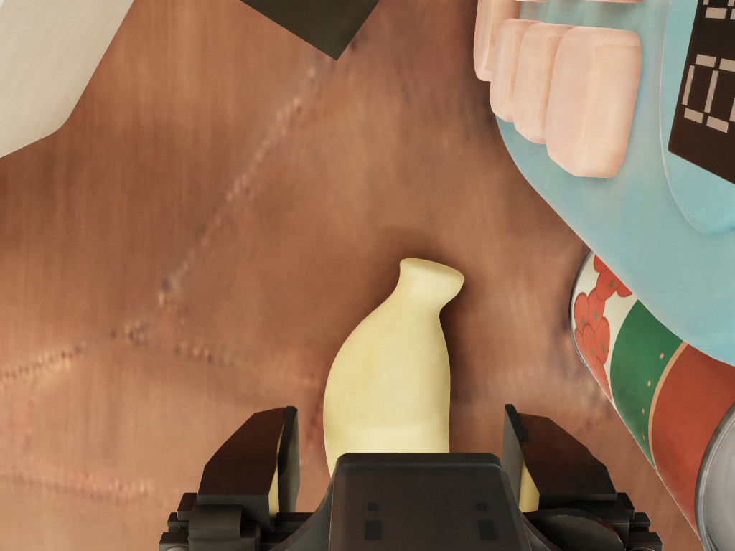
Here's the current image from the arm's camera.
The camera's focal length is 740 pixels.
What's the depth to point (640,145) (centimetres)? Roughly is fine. 9 centimetres
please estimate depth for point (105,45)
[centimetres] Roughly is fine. 18 centimetres
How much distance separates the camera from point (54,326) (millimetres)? 205 millimetres
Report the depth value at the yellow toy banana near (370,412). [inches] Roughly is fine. 7 inches
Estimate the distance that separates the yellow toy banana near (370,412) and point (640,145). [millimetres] 115 millimetres
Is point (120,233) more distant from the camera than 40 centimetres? nope
